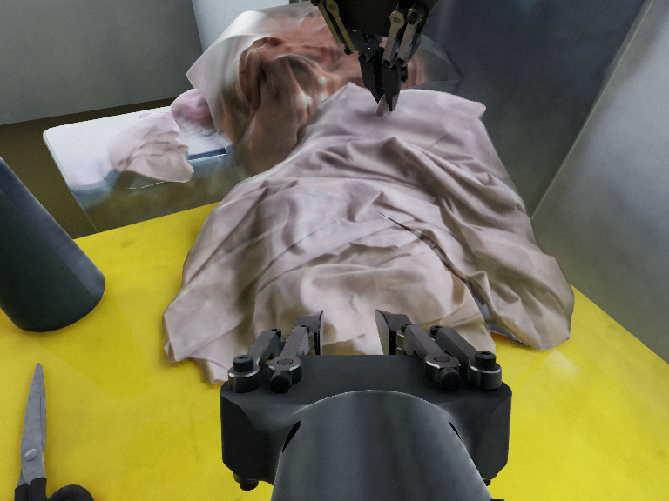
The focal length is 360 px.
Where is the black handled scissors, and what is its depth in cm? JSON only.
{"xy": [31, 435], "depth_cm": 23.8}
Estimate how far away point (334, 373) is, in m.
0.124
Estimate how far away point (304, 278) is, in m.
0.276
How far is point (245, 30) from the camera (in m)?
0.505
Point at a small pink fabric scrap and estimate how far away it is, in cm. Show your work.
Pixel: (139, 150)
Edge pixels: (101, 157), (187, 145)
Size in the image = √((187 - 101)² + (157 - 145)²) = 87 px
True size ≈ 11.0 cm
Depth = focal length · true size / size in the image = 360 · 11.0 / 87 = 45.5 cm
